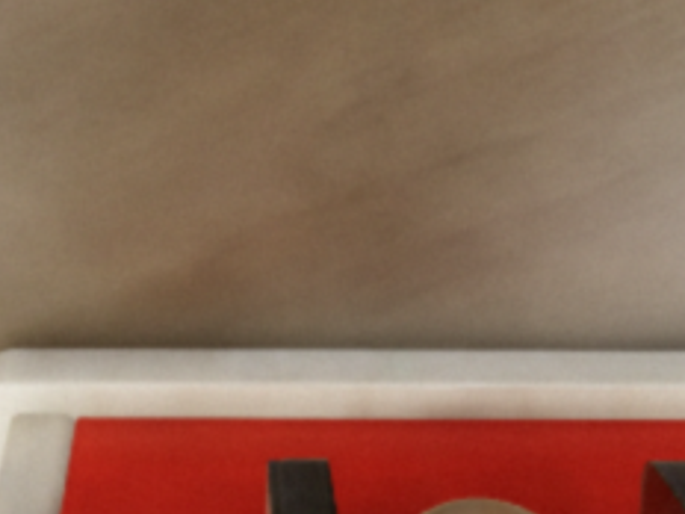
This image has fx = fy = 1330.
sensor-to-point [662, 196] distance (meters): 0.204
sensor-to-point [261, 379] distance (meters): 0.211
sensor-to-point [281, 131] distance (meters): 0.194
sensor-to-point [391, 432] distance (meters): 0.211
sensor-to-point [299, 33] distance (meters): 0.185
